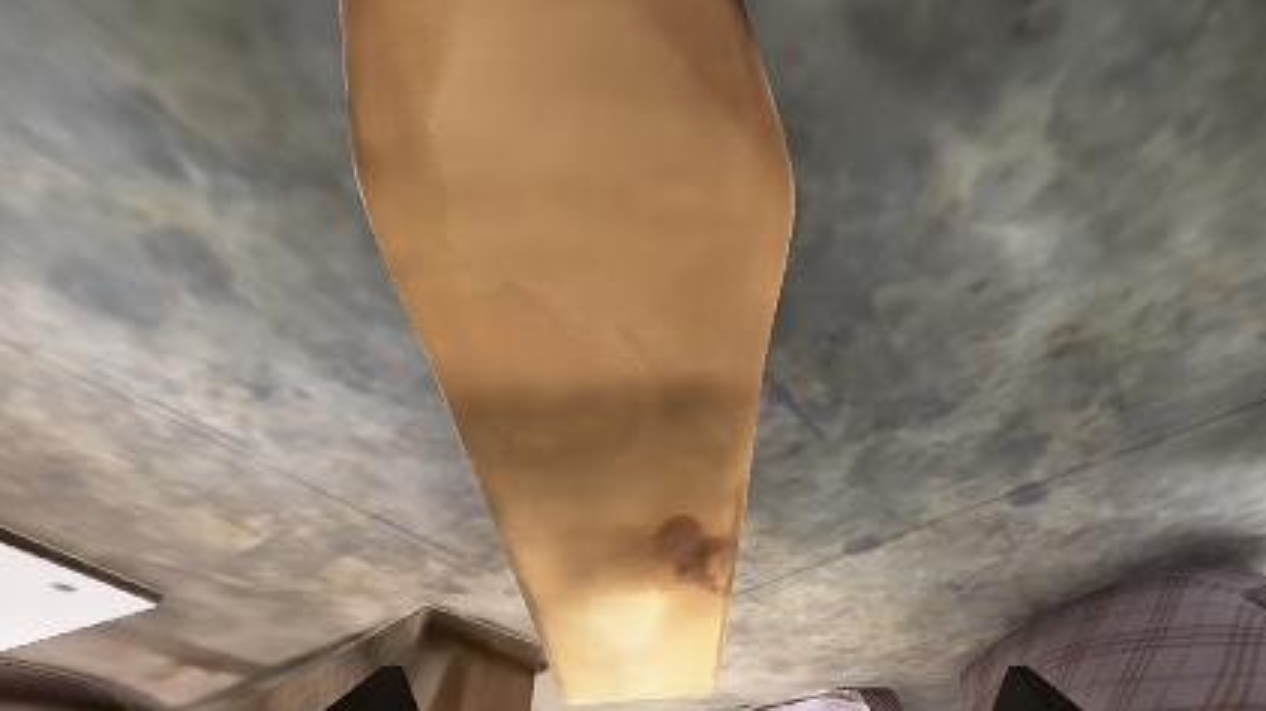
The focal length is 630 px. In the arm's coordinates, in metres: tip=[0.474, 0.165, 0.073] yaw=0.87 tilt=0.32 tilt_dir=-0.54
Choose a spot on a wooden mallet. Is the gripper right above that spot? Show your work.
Wooden mallet: at (541, 223)
Going straight down, the gripper lands at: (696, 511)
Offset right in the image: about -0.018 m
Offset up in the image: about 0.067 m
Image right, in the arm's axes = (cos(yaw), sin(yaw)) = (cos(0.87), sin(0.87)) = (0.645, 0.764)
Image up, in the arm's axes = (-sin(yaw), cos(yaw)) = (-0.764, 0.645)
Move = offset right * image right + offset up * image up = -0.018 * (0.645, 0.764) + 0.067 * (-0.764, 0.645) = (-0.063, 0.029) m
Goal = tip + move = (0.474, 0.165) + (-0.063, 0.029) = (0.411, 0.194) m
Distance to move = sqrt((-0.063)^2 + 0.029^2) = 0.069 m
Lined up (within 0.02 m)? 0.069 >= 0.02, so no
